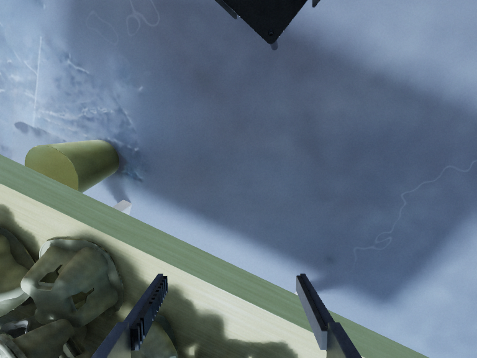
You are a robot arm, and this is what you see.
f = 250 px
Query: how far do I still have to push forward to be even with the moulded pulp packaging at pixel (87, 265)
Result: 3.7in
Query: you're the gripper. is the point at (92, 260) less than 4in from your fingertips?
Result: No
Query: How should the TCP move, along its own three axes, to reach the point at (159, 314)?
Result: 3.7in left / 4.3in down / 4.7in forward
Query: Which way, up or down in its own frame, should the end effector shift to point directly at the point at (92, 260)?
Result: Down
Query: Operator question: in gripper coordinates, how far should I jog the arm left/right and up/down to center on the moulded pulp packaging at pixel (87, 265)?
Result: 6.4in left / 1.3in down
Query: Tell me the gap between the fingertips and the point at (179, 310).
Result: 6.4in
